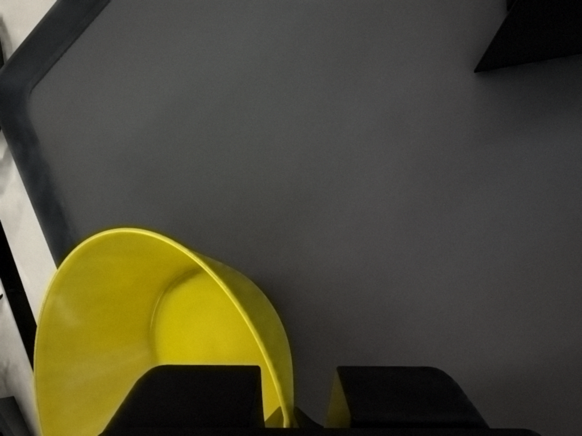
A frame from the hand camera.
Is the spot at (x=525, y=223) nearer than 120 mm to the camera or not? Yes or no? No.
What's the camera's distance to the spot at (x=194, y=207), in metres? I'd say 0.238 m.
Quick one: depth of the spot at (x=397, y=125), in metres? Roughly 0.179 m.
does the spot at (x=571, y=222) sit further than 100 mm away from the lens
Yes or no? Yes.
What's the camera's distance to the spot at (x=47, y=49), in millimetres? Depth: 281 mm.
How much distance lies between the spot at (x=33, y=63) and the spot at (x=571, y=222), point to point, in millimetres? About 498 mm, straight-line.
